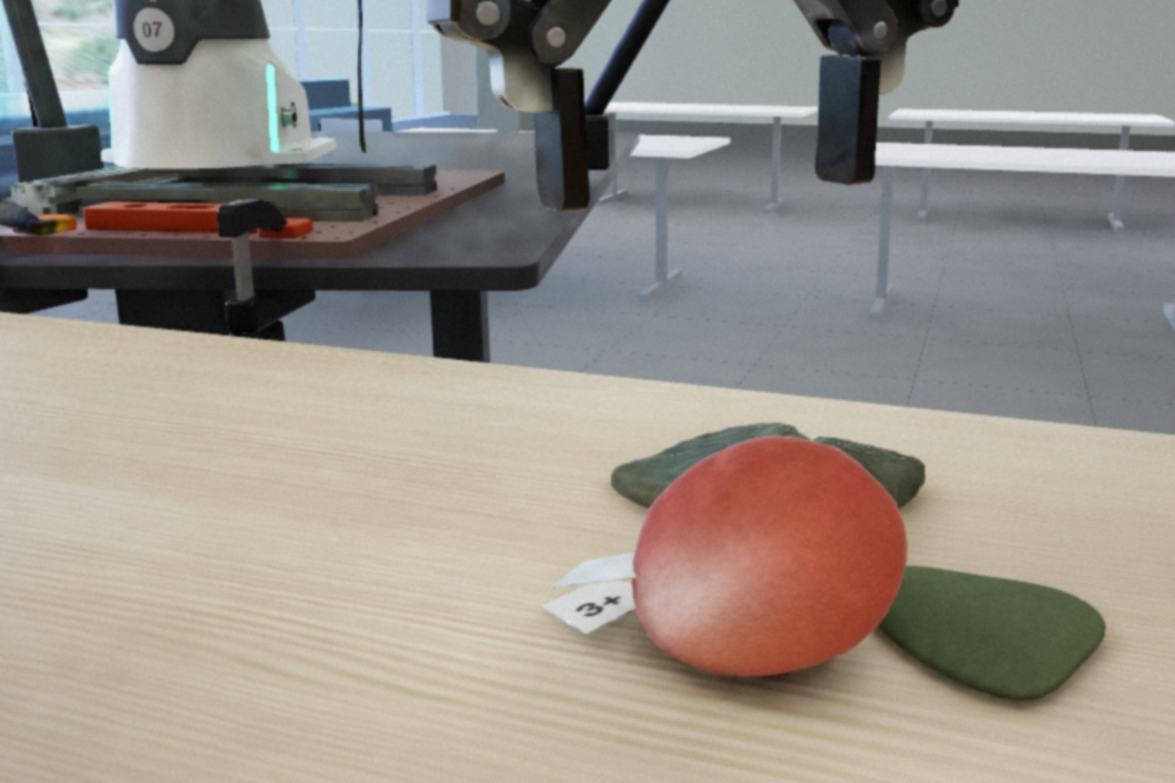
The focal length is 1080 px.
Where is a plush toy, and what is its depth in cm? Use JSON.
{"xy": [714, 541], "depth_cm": 29.2}
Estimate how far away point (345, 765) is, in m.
0.275
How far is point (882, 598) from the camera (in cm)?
29.5
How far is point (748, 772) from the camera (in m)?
0.272
